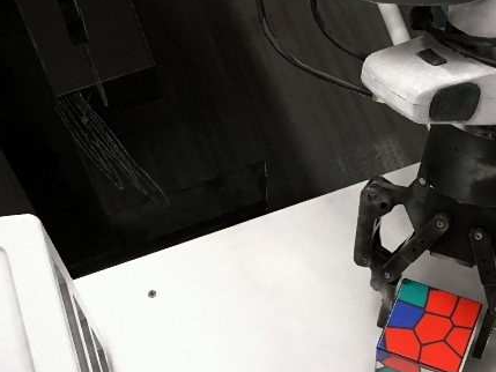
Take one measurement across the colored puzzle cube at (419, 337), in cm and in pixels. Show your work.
Physical size: about 5.9 cm
Endpoints: (385, 325), (467, 354)
Size in the image = sqrt((467 - 385)^2 + (354 - 325)^2) = 87 px
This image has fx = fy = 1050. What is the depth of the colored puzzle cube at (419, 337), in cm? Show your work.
Depth = focal length * physical size / size in the image = 1050 * 5.9 / 87 = 71.2 cm
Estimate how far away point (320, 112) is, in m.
1.88
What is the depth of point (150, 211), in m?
1.69
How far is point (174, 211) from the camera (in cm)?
169.1
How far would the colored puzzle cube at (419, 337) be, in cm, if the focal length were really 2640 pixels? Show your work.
Depth = focal length * physical size / size in the image = 2640 * 5.9 / 87 = 179.0 cm
